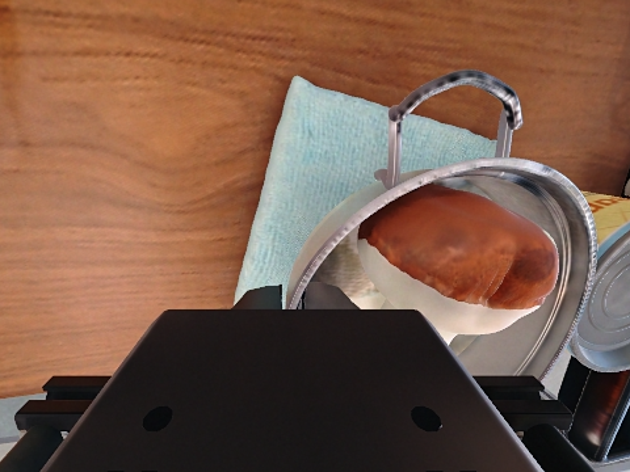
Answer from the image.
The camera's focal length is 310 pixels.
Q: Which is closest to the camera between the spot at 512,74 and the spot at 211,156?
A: The spot at 211,156
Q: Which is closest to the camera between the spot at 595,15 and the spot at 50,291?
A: The spot at 50,291
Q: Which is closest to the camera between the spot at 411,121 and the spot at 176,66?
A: The spot at 176,66
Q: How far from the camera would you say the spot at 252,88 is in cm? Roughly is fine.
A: Around 12 cm
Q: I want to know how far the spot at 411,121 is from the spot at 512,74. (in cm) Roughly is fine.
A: Around 5 cm
